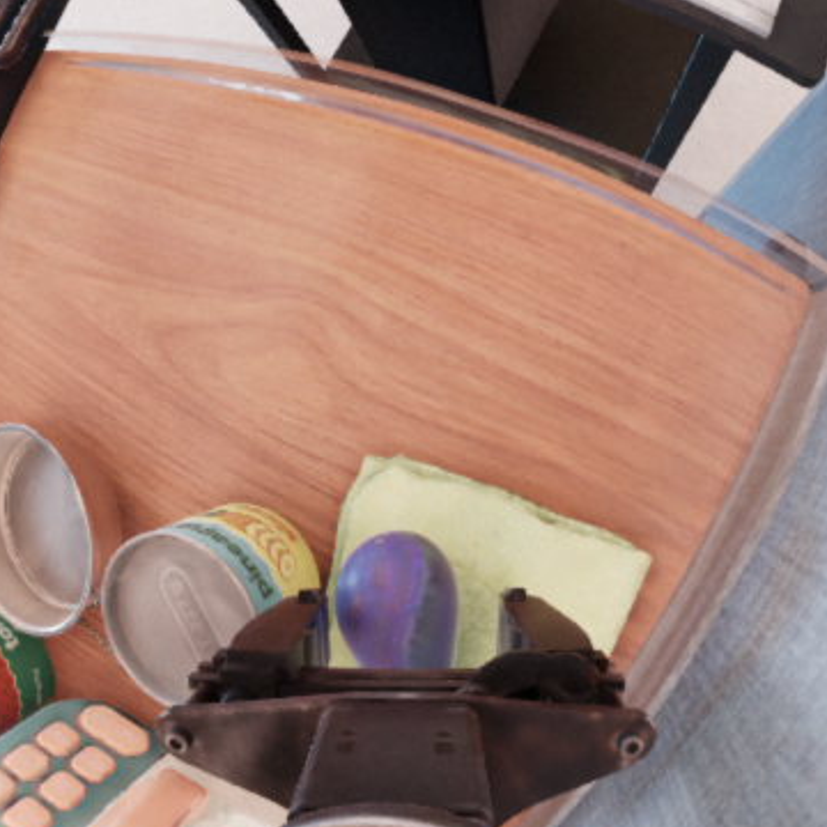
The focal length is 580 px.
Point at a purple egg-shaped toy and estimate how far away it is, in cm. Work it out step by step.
Pixel: (410, 577)
Edges: (333, 599), (459, 599)
Size in the image = 459 - 333 = 126 px
True size ≈ 3.9 cm
Depth = focal length × true size / size in the image = 580 × 3.9 / 126 = 18.0 cm
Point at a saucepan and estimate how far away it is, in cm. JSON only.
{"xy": [51, 497], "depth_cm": 24.0}
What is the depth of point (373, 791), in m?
0.076
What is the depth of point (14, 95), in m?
0.209
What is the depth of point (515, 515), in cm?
19.6
